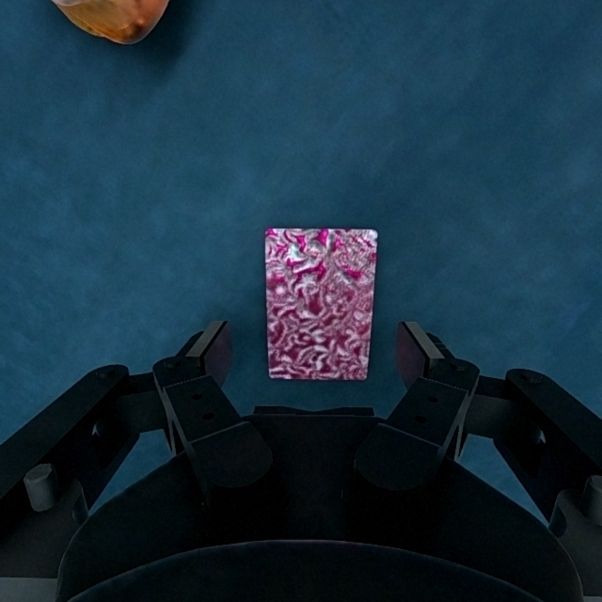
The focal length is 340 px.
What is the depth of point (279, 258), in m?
0.17
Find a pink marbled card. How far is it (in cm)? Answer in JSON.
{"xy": [301, 297], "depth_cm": 17.8}
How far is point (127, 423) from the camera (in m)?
0.10
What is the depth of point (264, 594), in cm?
2.4
